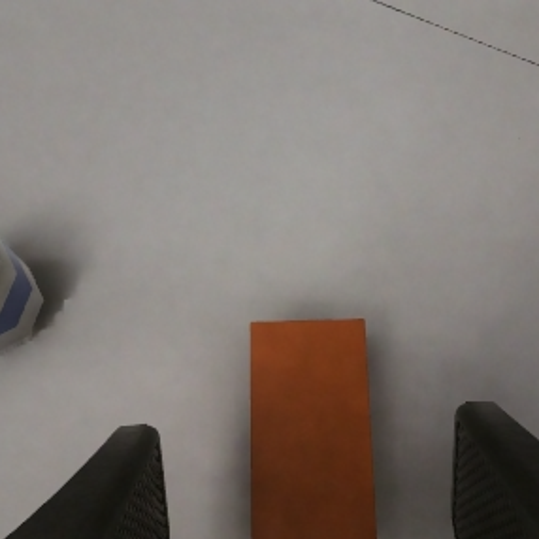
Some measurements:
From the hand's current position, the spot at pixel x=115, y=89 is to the left.
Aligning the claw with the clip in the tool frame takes 0.4 centimetres left and 2.2 centimetres down.
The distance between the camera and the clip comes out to 15.1 centimetres.
